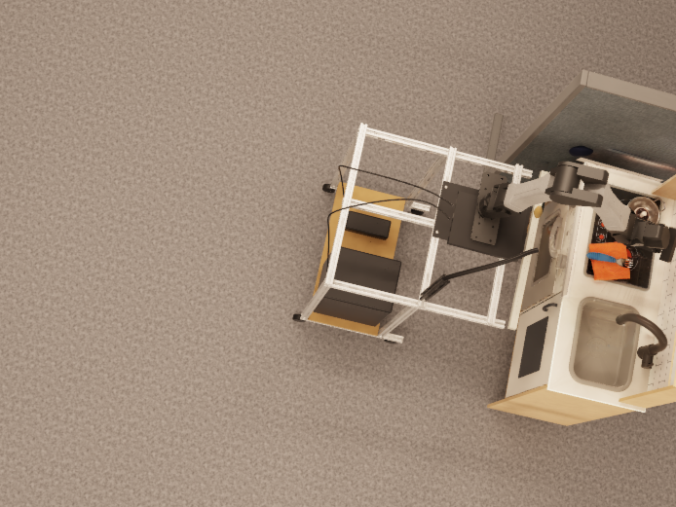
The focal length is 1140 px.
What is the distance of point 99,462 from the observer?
11.344 ft

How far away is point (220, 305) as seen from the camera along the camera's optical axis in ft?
11.86

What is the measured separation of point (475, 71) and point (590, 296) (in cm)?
111.4

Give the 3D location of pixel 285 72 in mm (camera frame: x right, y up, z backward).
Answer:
(-172, 601, -3816)

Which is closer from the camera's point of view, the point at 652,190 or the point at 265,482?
the point at 652,190

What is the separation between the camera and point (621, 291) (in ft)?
10.29

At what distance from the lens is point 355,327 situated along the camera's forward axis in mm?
3571

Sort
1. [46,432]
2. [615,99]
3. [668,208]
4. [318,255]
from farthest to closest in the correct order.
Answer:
1. [318,255]
2. [46,432]
3. [668,208]
4. [615,99]

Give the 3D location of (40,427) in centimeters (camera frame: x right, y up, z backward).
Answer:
(-88.5, -52.0, -345.6)

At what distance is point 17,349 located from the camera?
3.50 metres

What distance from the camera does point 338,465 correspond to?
355.7cm

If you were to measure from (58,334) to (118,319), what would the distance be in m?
0.18

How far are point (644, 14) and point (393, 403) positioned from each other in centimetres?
168.4

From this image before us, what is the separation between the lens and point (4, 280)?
11.599ft

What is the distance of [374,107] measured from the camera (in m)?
3.83

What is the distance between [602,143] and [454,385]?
3.051ft

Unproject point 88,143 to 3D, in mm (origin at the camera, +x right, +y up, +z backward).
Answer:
(-789, 348, -3667)

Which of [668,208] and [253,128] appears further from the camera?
[253,128]

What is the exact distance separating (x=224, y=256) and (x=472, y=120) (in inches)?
38.07

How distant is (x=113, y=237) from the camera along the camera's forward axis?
3612 millimetres

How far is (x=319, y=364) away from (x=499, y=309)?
0.62 metres

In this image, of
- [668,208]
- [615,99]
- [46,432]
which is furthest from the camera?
[46,432]
